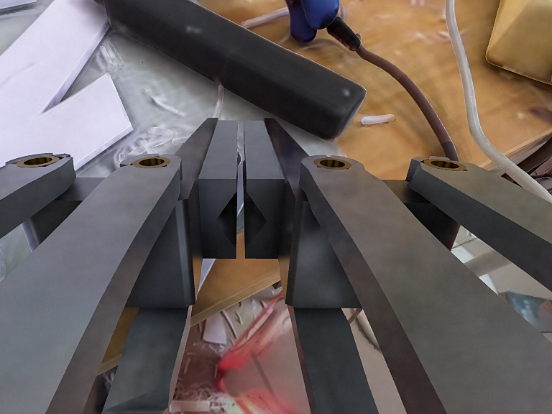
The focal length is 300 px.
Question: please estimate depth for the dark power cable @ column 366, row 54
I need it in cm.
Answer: Around 15.8 cm.

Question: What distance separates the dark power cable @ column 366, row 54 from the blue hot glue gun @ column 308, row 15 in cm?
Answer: The distance is about 3.5 cm.

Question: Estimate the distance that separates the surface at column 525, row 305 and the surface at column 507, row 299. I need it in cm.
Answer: Just about 4.3 cm.

